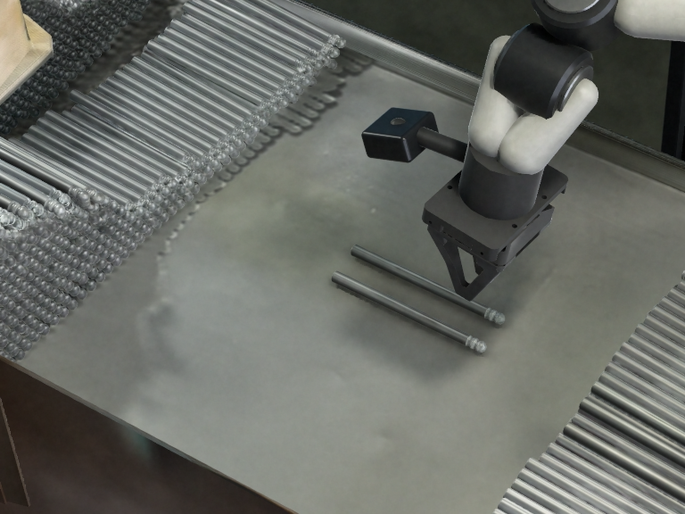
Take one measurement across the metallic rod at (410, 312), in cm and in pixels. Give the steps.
True size ≈ 14.3 cm
Opposite edges: (331, 274), (486, 349)
Apparent size = √((486 − 331)² + (349 − 274)²) = 172 px
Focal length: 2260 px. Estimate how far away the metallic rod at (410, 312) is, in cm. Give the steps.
Distance = focal length × true size / apparent size = 2260 × 14.3 / 172 = 187.9 cm
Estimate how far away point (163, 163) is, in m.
1.890
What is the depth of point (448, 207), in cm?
162.3
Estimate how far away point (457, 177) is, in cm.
164.6
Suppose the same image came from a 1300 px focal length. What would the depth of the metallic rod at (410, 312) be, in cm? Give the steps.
Distance = focal length × true size / apparent size = 1300 × 14.3 / 172 = 108.1 cm
